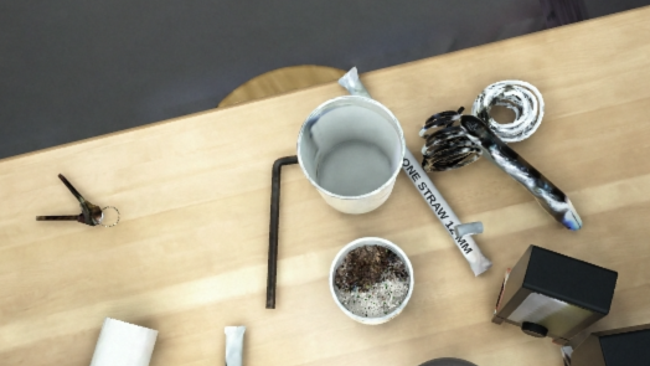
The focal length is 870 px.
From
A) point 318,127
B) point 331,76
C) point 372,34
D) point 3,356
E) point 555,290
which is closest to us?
point 555,290

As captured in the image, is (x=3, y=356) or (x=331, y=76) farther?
(x=331, y=76)

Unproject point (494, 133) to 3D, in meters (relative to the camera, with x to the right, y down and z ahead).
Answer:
(0.163, -0.048, 0.833)

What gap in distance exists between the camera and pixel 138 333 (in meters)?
0.828

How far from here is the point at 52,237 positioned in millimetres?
905

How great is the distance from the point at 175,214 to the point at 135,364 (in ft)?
0.529

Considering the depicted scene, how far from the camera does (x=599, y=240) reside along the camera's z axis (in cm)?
86.4

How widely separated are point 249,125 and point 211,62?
3.647 ft

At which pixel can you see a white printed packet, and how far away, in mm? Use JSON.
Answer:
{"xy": [467, 249], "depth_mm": 858}

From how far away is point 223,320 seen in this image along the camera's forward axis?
872 mm

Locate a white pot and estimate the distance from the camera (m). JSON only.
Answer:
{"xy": [372, 284], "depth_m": 0.830}

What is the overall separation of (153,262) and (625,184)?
487 mm

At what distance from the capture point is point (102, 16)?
2.037 metres

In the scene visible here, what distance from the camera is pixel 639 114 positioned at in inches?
35.05

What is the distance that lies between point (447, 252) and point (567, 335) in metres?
0.144

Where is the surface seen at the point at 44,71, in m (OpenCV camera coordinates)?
(-0.652, -0.259, 2.012)

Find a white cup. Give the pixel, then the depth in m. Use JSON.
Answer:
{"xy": [351, 165], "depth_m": 0.896}

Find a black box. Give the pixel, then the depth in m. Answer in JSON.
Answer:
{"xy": [556, 308], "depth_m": 0.716}

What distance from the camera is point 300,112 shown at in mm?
917

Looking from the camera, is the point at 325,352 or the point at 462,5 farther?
the point at 462,5

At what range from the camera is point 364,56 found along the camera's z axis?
1.975 m
